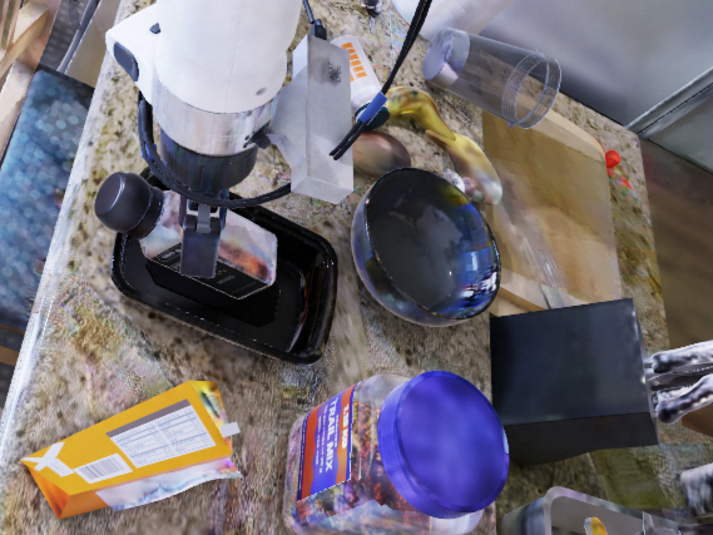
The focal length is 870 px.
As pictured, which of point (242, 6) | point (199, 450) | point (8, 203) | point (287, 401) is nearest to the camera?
point (242, 6)

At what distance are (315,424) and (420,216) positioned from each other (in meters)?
0.332

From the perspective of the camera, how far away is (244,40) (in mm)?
501

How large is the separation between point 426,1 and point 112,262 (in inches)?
13.28

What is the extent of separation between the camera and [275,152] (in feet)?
3.113

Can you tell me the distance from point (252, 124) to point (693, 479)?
95.3cm

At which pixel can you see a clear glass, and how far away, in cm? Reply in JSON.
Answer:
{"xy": [459, 72], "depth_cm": 110.8}

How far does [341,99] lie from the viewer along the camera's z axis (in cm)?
64.8

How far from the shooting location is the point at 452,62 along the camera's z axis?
110.1 centimetres

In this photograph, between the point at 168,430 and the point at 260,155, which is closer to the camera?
the point at 168,430

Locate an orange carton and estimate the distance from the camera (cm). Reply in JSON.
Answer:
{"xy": [117, 455], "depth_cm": 67.0}

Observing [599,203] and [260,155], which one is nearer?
[260,155]

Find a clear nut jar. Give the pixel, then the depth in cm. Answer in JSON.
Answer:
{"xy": [343, 518], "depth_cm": 69.6}

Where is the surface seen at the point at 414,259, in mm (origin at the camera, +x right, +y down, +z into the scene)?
(65, -9, 992)

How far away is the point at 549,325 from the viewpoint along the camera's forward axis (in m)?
1.043

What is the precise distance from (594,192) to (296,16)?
982 mm

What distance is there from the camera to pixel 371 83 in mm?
1004

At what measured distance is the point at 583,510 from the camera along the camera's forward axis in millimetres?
1050

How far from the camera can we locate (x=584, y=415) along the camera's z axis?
975mm

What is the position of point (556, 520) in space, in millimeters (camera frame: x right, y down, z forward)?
(245, 309, 1080)

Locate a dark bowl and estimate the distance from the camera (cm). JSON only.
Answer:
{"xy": [434, 244], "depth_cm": 101.1}
